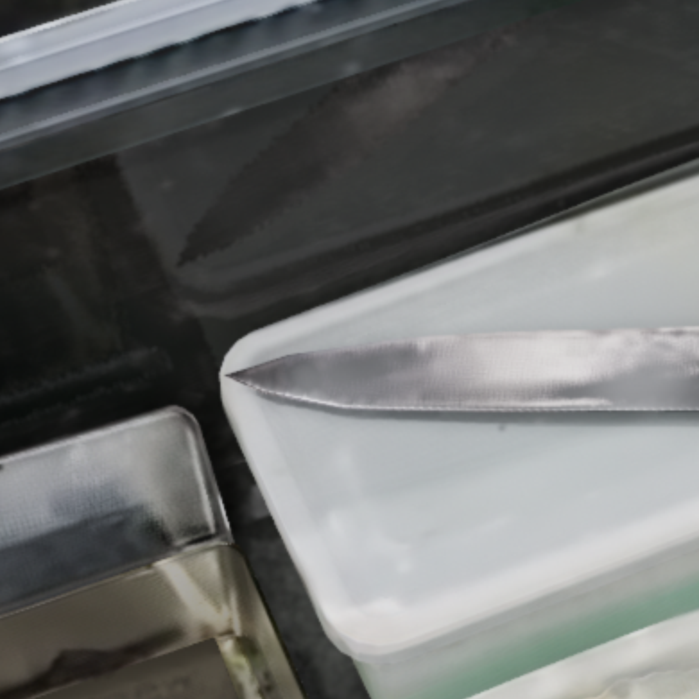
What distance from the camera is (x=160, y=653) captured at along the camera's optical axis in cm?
102.1

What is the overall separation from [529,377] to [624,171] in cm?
13.3

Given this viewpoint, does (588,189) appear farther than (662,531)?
Yes

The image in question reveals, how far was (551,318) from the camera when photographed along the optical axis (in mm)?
991

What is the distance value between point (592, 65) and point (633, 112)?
0.046m

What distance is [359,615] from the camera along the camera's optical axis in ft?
2.944

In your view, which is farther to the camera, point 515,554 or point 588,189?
point 588,189

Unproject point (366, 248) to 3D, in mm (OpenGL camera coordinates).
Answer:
(8, 47, -1003)

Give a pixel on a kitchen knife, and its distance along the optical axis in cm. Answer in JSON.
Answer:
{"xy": [380, 371], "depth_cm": 96.8}

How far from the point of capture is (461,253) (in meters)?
1.012

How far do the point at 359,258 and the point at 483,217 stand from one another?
63 mm

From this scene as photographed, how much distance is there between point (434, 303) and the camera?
100.0 centimetres

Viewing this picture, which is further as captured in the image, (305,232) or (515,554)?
(305,232)

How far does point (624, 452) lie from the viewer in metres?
0.943

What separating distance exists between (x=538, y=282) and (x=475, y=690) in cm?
19.2

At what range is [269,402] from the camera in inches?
38.27

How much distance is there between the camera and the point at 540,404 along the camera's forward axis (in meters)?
0.949

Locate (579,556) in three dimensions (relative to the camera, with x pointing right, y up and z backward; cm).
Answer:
(9.7, -8.8, -90.8)
